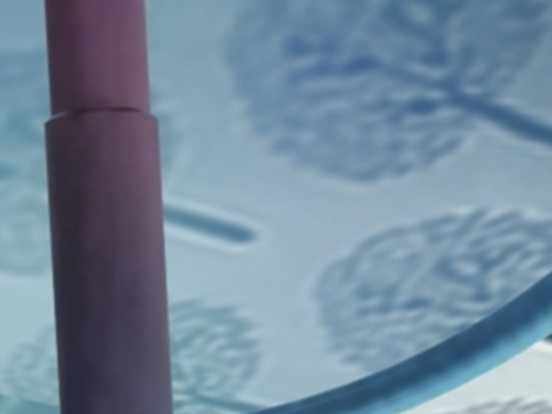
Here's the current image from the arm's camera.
Could you estimate how far the pink-purple stick at (108, 25) is from the camera, in centimetres? Format: JSON
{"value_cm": 10}
am i right that the spot at pixel (468, 392) is further from camera than the spot at pixel (72, 203)
Format: JSON
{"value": true}
What depth would a depth sensor at the camera report for the spot at pixel (97, 355), in centimetres? Format: JSON
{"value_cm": 10}
quick q: the spot at pixel (90, 81) under 7 cm from the cam? Format: JSON
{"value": false}
Next, the distance between the spot at pixel (468, 392) and the pink-purple stick at (108, 25). Answer in centimetres. Format: JSON
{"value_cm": 19}
what is distance of the spot at pixel (62, 346) to the camera
Answer in centimetres. Format: JSON
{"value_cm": 10}
What is the depth value of the spot at pixel (89, 268), in centimetres? Format: JSON
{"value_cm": 10}
How much distance separates the camera from the spot at pixel (392, 383), in centimetres? Format: JSON
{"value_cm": 11}
